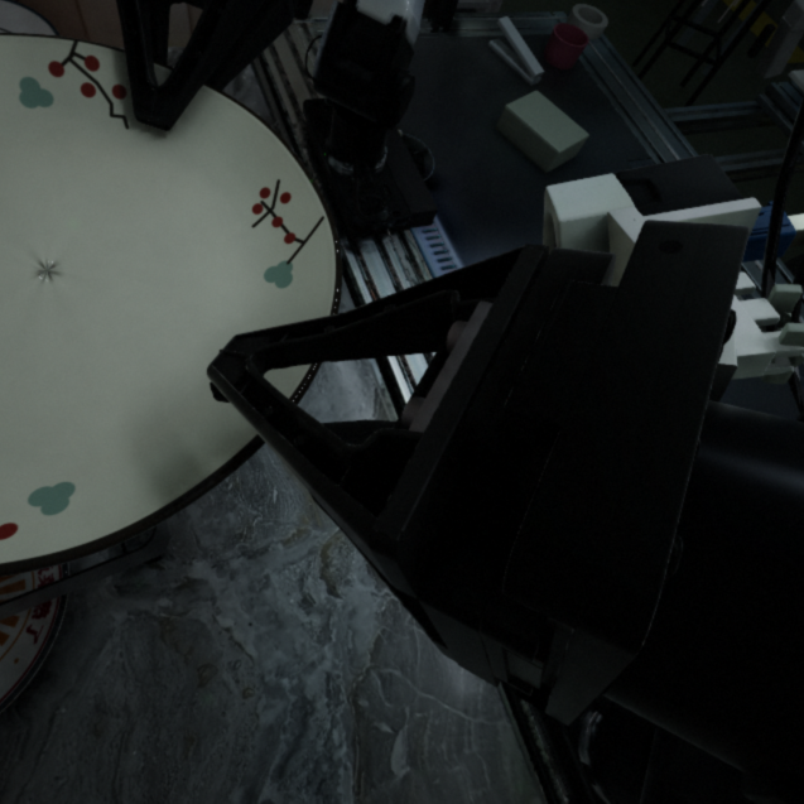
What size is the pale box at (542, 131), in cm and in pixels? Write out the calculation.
Actual size ≈ 11.1 cm
Endpoints: (509, 103), (572, 157)
Size in pixels = √((572 - 509)² + (157 - 103)²) = 83 px
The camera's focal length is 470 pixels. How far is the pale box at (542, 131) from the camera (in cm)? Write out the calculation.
Distance = focal length · actual size / size in pixels = 470 · 11.1 / 83 = 62.9 cm
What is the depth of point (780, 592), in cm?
6.2
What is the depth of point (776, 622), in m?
0.061
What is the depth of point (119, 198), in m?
0.178
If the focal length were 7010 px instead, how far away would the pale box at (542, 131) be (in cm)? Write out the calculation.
Distance = focal length · actual size / size in pixels = 7010 · 11.1 / 83 = 937.5 cm
